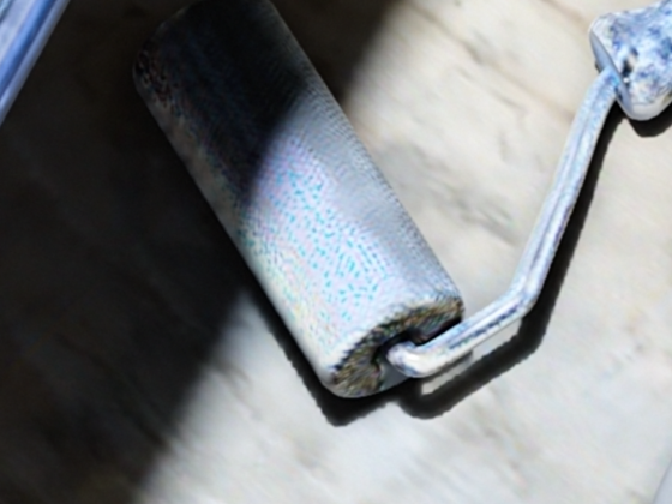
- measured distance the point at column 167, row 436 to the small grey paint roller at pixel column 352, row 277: 0.2 feet
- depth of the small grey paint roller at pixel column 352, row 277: 4.1 feet
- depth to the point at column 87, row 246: 4.2 feet
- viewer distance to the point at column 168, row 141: 4.3 feet
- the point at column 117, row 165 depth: 4.3 feet
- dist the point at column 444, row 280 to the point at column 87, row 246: 0.3 feet
